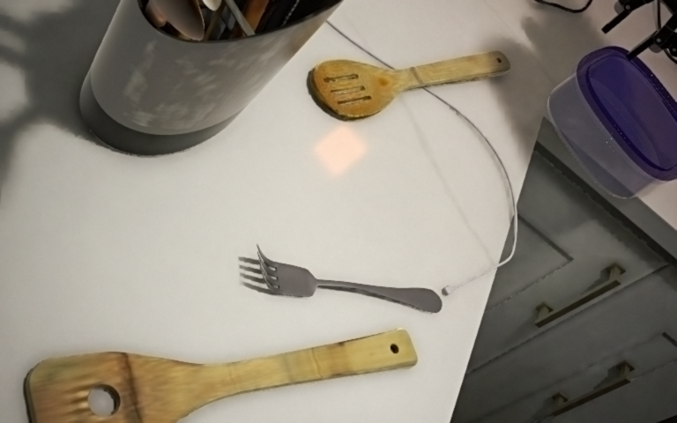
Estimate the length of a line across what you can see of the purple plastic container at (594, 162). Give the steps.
Actual size ~ 15.3 cm
Edge pixels: (558, 86), (640, 193)
Size in pixels = sqrt((640 - 558)**2 + (193 - 86)**2) = 135 px
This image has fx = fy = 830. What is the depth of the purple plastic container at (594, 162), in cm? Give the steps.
Distance from the camera = focal length * actual size / size in pixels = 830 * 15.3 / 135 = 94.1 cm
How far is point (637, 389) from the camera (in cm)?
120.3
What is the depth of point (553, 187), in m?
1.016
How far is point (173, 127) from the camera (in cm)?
56.8
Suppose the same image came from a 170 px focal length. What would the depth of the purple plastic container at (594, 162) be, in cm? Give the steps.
Distance from the camera = focal length * actual size / size in pixels = 170 * 15.3 / 135 = 19.3 cm
